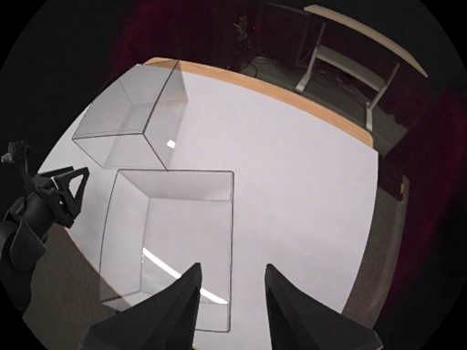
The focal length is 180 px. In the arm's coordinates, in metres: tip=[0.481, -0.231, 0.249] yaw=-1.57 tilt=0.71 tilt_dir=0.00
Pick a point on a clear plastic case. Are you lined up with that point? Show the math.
Clear plastic case: at (125, 116)
Where the gripper would land if lowered vertically: (233, 261)
Gap right in the image ≈ -0.157 m
Gap up in the image ≈ 0.174 m
Image right, in the arm's axes = (cos(yaw), sin(yaw)) = (cos(-1.57), sin(-1.57)) = (0.001, -1.000)
Image up, in the arm's axes = (-sin(yaw), cos(yaw)) = (1.000, 0.001)
Move = gap right × image right + gap up × image up = -0.157 × (0.001, -1.000) + 0.174 × (1.000, 0.001) = (0.174, 0.157) m
Goal = tip + move = (0.481, -0.231) + (0.174, 0.157) = (0.655, -0.074) m
Distance to move = √(0.174² + 0.157²) = 0.234 m
Lined up (within 0.02 m)? 0.234 ≥ 0.02, so no
